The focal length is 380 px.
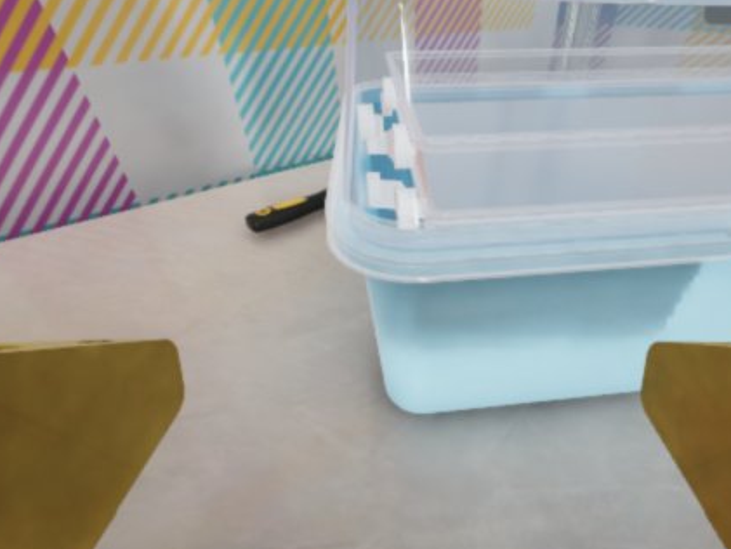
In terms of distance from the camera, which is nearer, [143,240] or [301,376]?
[301,376]

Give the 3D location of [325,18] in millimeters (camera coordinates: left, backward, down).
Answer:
(27, -319, -204)

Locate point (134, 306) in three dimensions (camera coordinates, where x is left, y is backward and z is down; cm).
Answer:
(10.1, -19.2, 1.5)

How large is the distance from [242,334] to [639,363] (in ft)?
0.491

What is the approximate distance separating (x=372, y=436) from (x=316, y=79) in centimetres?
30.7

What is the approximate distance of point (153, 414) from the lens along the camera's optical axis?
0.251 feet

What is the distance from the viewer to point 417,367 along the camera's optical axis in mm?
108

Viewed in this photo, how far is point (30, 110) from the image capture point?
26.5 cm

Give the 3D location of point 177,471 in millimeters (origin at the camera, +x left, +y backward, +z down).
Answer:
(54, -123, 59)

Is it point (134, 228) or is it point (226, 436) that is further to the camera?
point (134, 228)

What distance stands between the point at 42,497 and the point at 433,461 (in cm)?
8.9

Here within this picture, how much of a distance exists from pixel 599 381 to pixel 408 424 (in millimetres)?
65

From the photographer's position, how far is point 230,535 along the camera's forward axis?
0.106 m

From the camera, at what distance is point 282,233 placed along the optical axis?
0.235 m

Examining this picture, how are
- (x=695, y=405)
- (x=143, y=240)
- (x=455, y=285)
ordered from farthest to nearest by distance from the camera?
(x=143, y=240), (x=455, y=285), (x=695, y=405)

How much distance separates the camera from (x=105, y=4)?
259mm

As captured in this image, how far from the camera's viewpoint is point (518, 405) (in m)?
0.125

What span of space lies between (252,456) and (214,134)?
10.44 inches

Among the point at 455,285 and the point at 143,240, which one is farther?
the point at 143,240

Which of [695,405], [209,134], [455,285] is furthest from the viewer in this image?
[209,134]

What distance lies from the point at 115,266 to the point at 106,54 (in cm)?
14.4

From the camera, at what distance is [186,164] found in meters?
0.318

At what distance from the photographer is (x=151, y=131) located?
298 millimetres
